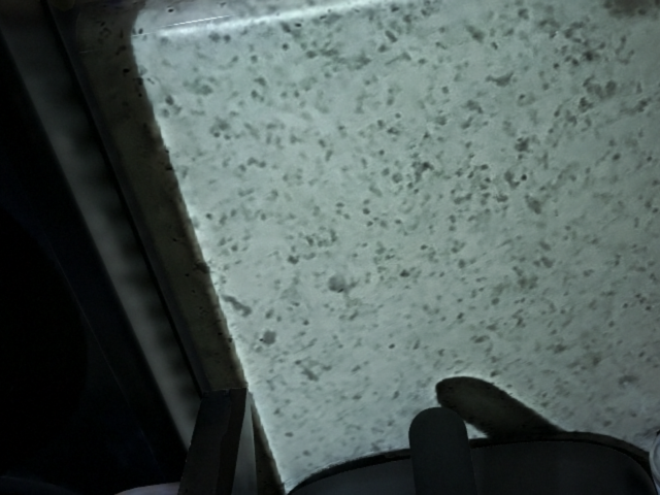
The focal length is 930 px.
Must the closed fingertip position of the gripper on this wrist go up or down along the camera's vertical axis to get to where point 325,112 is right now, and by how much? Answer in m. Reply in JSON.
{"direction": "up", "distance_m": 0.088}

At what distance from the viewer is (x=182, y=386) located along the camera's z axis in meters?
0.494

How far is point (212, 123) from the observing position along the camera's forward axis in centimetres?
42.2

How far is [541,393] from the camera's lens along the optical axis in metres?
0.564

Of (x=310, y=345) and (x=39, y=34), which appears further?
(x=310, y=345)

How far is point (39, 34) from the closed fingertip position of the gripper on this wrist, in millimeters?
257

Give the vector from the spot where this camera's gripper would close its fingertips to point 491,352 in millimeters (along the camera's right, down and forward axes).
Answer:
(63, 33, 367)

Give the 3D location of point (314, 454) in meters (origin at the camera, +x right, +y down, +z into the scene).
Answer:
(-0.010, 0.133, 0.601)

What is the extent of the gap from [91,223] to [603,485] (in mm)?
352

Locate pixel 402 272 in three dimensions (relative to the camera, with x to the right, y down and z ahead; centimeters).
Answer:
(3.8, 1.3, 49.0)

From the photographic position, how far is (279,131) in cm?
42.6

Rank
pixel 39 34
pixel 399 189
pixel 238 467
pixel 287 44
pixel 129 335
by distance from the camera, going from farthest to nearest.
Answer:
1. pixel 399 189
2. pixel 129 335
3. pixel 287 44
4. pixel 39 34
5. pixel 238 467

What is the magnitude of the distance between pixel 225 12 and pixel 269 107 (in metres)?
0.048

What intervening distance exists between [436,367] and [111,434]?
18.7cm

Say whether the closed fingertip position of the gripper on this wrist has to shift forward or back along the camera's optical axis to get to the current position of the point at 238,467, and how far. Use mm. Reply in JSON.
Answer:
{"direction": "back", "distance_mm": 40}

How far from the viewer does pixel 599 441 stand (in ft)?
1.970

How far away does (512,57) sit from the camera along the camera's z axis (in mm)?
402

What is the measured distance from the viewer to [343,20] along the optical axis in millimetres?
388

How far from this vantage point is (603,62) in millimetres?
405

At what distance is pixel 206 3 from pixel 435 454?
266 mm

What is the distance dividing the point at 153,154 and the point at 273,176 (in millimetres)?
57

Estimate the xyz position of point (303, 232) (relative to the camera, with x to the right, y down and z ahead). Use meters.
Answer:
(-0.013, -0.008, 0.469)

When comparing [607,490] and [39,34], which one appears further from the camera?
[607,490]

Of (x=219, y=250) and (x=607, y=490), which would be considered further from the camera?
(x=607, y=490)

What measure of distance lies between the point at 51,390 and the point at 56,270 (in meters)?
0.086

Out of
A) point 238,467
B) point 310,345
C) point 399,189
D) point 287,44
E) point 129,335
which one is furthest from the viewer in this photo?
point 310,345

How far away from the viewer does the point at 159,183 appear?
0.444 meters
